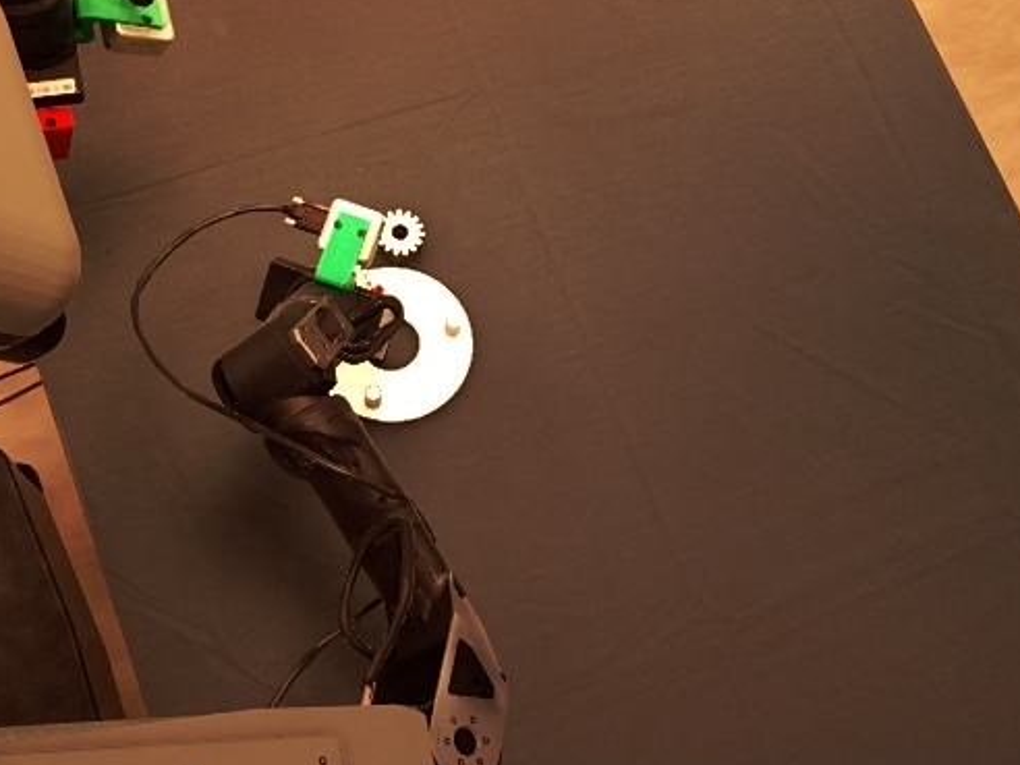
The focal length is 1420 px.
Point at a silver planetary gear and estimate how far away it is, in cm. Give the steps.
Pixel: (411, 247)
Edge pixels: (395, 265), (408, 211)
Apparent size = sqrt((408 - 395)^2 + (265 - 211)^2) = 56 px
Physical size: about 4.8 cm
Distance = focal length * physical size / apparent size = 1420 * 4.8 / 56 = 121.7 cm
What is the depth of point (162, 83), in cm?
126.7
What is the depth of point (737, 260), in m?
1.307
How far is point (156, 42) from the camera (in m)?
0.982
